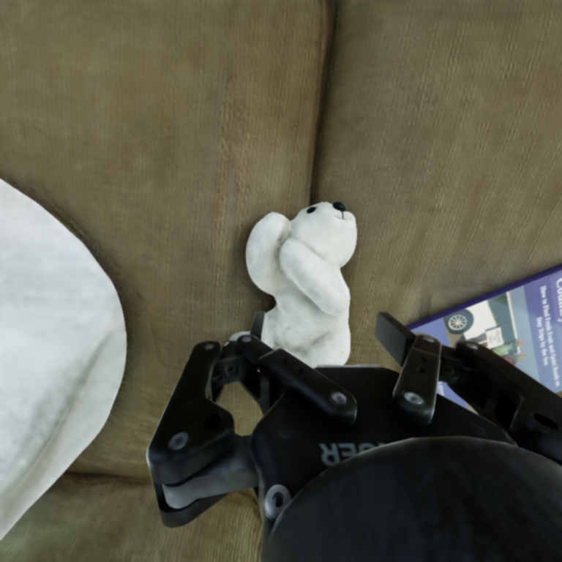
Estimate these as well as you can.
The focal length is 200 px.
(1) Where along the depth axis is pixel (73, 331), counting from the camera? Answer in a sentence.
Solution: From the lens, pixel (73, 331) is about 140 millimeters away.
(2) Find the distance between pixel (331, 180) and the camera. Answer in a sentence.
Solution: The camera depth at pixel (331, 180) is 221 millimeters.
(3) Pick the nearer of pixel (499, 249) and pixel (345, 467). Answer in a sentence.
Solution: Out of pixel (499, 249) and pixel (345, 467), closest to the camera is pixel (345, 467).
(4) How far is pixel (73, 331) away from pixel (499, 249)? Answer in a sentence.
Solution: A straight line from pixel (73, 331) to pixel (499, 249) would be 392 millimeters long.
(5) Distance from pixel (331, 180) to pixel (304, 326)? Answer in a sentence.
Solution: A string stretched from pixel (304, 326) to pixel (331, 180) would measure 158 millimeters.
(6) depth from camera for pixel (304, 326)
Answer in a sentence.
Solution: Pixel (304, 326) is at a depth of 183 millimeters.
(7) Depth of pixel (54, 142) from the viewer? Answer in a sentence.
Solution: Looking through the camera, pixel (54, 142) is about 190 millimeters away.
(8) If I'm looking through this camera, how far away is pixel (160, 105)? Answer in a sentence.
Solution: The distance between the camera and pixel (160, 105) comes out to 188 millimeters.
